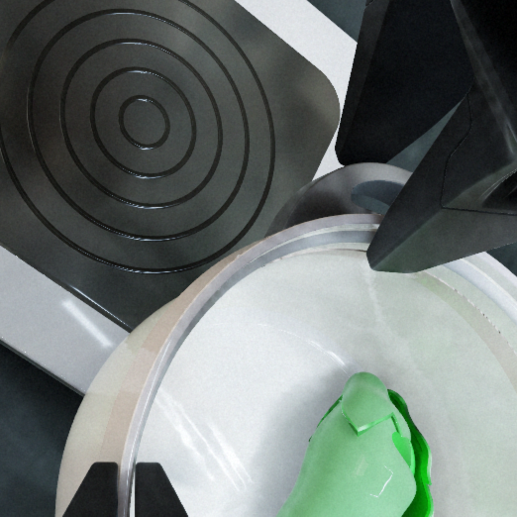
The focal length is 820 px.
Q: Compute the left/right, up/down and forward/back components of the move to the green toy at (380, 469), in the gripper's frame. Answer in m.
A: The gripper should go 0.057 m right, 0.035 m down and 0.037 m forward.
